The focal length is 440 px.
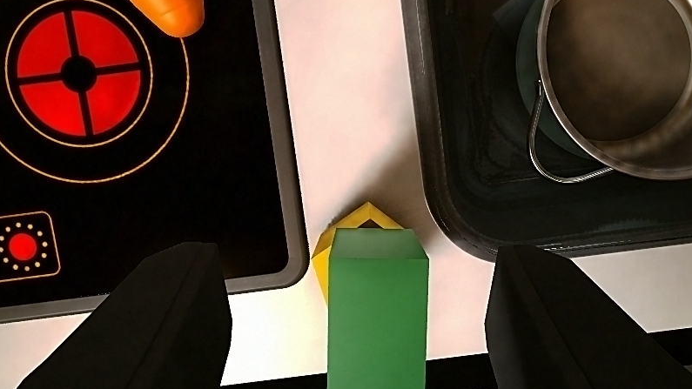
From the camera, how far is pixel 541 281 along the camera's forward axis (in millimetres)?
72

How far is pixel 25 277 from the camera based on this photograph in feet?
0.65

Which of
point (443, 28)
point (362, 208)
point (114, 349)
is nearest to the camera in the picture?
point (114, 349)

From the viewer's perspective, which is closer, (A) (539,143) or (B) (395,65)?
(B) (395,65)

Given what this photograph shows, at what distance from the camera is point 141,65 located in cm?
18.4

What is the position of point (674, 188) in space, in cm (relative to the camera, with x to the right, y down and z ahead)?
(17.6, -0.3, 23.3)

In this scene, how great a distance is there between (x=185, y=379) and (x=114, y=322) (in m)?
0.01

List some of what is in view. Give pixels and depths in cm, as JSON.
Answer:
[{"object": "green block", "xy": [392, 308], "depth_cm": 11.7}]

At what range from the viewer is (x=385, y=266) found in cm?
11.5

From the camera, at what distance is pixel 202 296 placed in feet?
0.24

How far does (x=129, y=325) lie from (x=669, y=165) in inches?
9.24

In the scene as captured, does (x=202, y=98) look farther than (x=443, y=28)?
No

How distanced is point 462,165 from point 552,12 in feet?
0.32

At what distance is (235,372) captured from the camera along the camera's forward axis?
0.20 meters

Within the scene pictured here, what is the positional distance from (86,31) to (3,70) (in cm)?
3.8

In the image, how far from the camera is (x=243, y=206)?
191 mm

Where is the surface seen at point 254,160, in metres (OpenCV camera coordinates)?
(-0.038, -0.015, 0.188)

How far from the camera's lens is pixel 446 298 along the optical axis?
19.7cm
